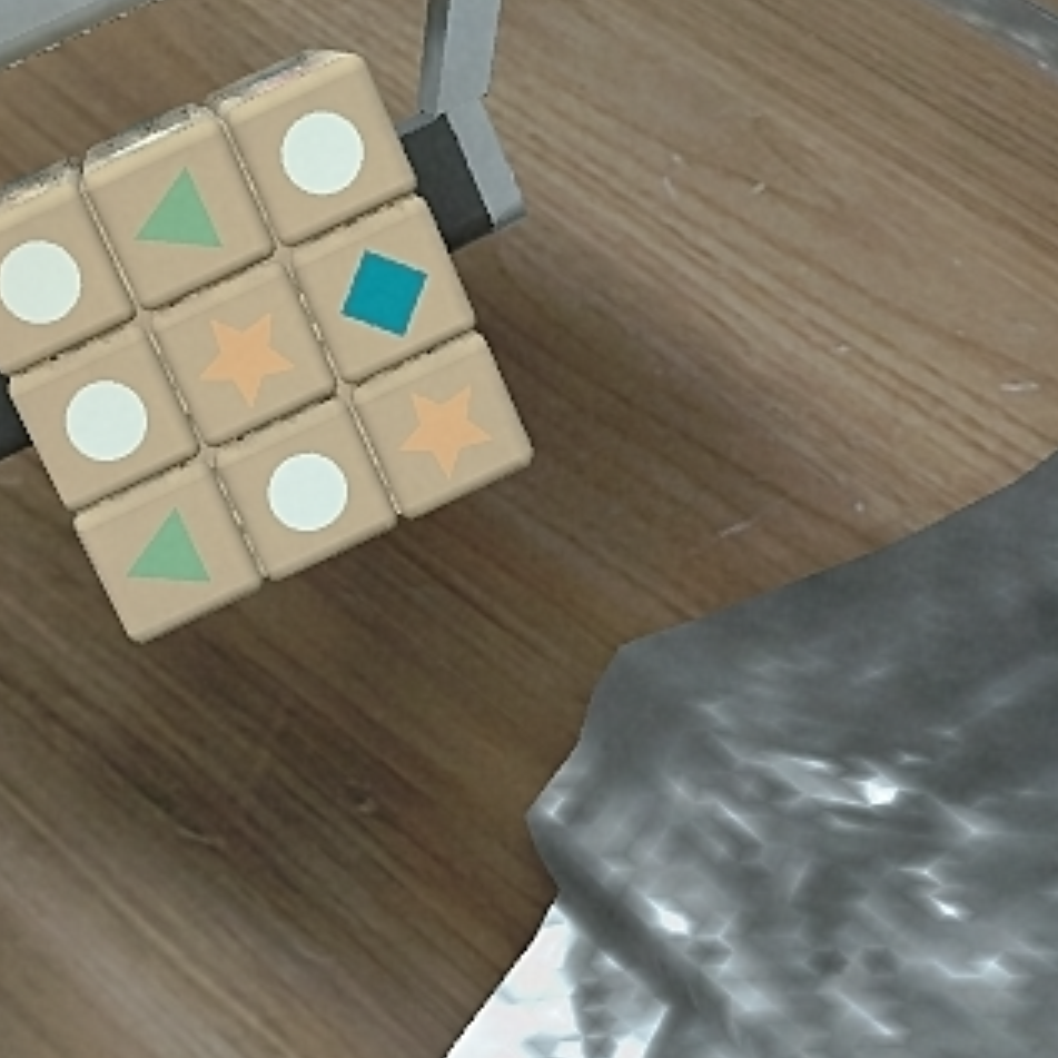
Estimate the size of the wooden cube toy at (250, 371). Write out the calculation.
Real size ≈ 6.1 cm
Opposite edges: (138, 127), (335, 554)
Size in pixels = √((335 − 138)² + (554 − 127)²) = 470 px
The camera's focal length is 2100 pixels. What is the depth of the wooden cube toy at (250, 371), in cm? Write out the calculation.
Depth = focal length × real size ÷ size in pixels = 2100 × 6.1 ÷ 470 = 27.3 cm
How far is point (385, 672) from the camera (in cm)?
45.8
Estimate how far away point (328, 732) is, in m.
0.450
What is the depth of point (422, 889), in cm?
43.1
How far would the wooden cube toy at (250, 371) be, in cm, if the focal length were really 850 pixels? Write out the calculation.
Depth = focal length × real size ÷ size in pixels = 850 × 6.1 ÷ 470 = 11.0 cm
